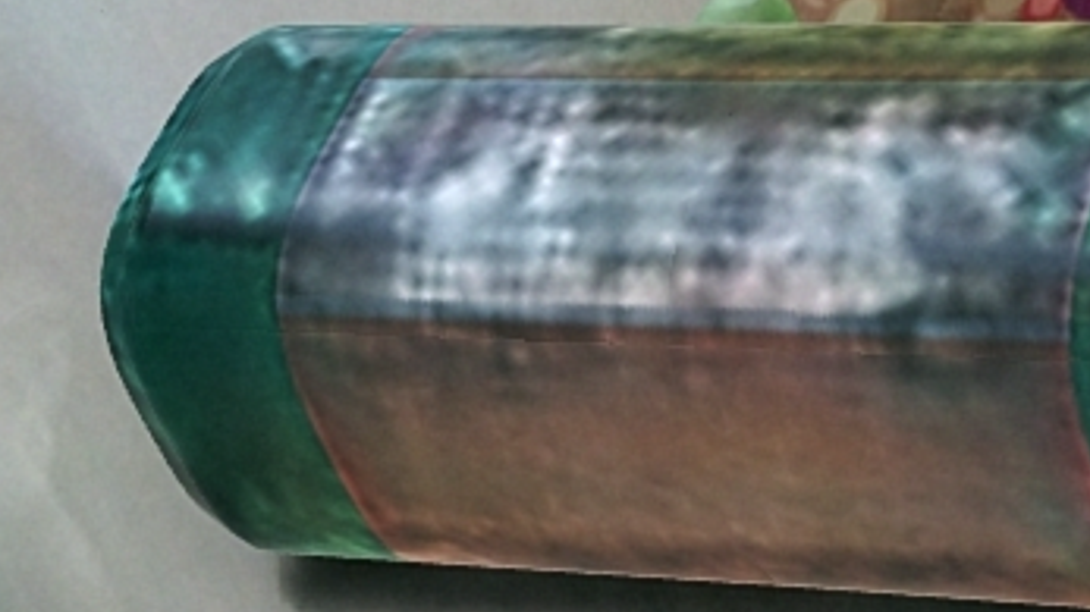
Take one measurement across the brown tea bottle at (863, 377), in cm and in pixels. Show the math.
Actual size ≈ 7.1 cm
Endpoints: (863, 22), (863, 589)
Size in the image = 589 - 22 = 567 px
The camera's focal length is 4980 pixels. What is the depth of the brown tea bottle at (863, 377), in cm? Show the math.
Depth = focal length * actual size / size in the image = 4980 * 7.1 / 567 = 62.4 cm
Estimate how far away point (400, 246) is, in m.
0.62
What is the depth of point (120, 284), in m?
0.64
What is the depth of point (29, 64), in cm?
77.9
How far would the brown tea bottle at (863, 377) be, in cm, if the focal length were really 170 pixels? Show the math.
Depth = focal length * actual size / size in the image = 170 * 7.1 / 567 = 2.1 cm
